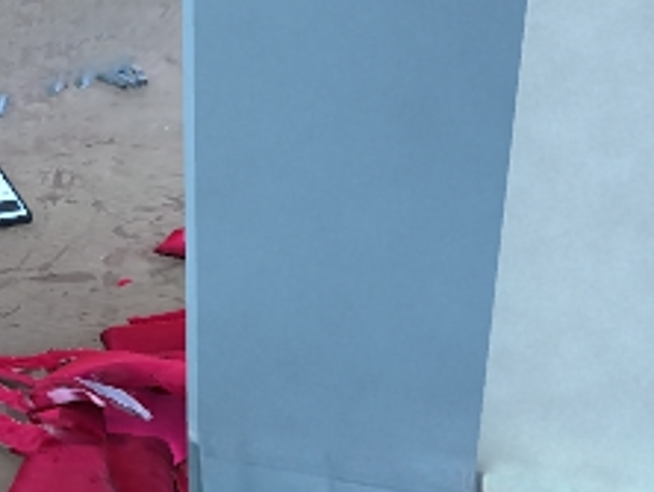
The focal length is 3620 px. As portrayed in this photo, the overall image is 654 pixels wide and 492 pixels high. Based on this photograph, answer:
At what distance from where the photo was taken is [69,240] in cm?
493.6

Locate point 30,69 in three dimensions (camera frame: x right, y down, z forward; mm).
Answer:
(-442, -264, 5416)

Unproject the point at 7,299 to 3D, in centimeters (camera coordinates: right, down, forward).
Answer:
(-42.2, 7.0, 478.6)

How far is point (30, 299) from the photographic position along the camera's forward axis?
188.48 inches

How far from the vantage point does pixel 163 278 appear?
484.4 centimetres

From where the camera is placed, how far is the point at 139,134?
522.9cm

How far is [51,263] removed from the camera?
4875mm

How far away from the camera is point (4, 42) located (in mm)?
5498

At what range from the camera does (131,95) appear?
534.1 cm

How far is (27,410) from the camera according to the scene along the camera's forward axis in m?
4.485

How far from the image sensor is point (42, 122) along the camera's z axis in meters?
5.258
